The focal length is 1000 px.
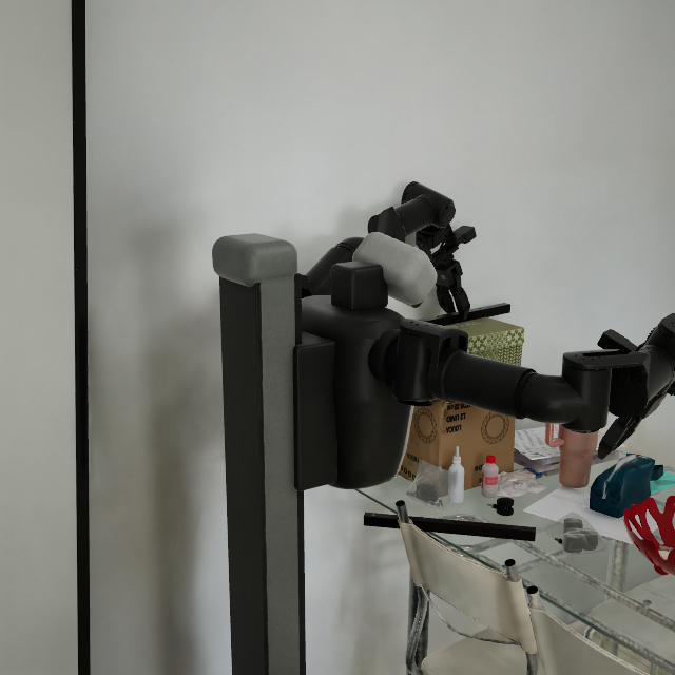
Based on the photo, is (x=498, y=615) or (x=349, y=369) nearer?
(x=349, y=369)

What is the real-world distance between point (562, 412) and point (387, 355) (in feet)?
1.133

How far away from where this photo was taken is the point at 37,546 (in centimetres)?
219.0

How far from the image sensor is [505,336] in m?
2.577

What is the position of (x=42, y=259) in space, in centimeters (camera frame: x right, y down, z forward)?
(-61.0, -16.0, 206.9)

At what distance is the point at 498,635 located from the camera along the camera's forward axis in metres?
2.462

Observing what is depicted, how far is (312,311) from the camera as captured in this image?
191.7 cm

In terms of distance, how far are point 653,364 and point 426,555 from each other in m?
0.759

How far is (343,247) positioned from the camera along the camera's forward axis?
2.251m

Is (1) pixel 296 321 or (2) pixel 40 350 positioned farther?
(2) pixel 40 350

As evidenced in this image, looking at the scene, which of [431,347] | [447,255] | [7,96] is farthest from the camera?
[447,255]

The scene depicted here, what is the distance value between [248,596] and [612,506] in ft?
3.224

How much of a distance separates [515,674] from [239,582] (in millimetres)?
748

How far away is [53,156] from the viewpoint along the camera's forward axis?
2.038 m

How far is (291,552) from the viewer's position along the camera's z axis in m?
1.888

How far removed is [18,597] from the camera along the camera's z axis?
7.181ft

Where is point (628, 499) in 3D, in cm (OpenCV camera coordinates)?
(71.0, 39.6, 244.3)
